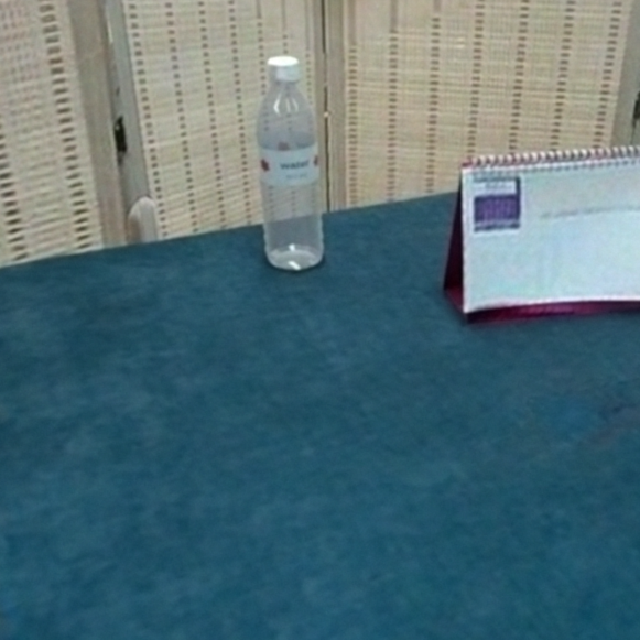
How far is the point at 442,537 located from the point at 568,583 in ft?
0.303

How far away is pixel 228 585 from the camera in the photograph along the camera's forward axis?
556 mm

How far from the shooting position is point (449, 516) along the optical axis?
0.600 meters

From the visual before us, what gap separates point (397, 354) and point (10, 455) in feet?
1.114

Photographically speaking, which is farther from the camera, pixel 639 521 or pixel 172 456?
pixel 172 456

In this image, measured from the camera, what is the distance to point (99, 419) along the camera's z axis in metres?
0.714

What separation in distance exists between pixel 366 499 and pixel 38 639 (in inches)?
9.22

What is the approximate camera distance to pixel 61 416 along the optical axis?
718 millimetres

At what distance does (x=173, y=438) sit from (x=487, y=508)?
259mm

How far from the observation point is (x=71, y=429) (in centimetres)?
70.4

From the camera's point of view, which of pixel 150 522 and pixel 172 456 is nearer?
pixel 150 522

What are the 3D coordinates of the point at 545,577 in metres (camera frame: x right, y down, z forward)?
(0.152, 0.174, 0.547)

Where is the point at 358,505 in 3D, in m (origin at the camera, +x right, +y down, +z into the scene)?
(0.029, 0.137, 0.614)

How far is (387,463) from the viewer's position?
652mm

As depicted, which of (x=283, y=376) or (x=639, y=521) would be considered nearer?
(x=639, y=521)

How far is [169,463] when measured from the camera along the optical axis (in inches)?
26.09

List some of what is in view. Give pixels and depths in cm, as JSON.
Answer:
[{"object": "desk calendar", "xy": [512, 252], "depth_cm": 79.7}, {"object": "clear water bottle", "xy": [302, 191], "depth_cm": 87.7}]

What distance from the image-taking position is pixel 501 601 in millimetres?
532
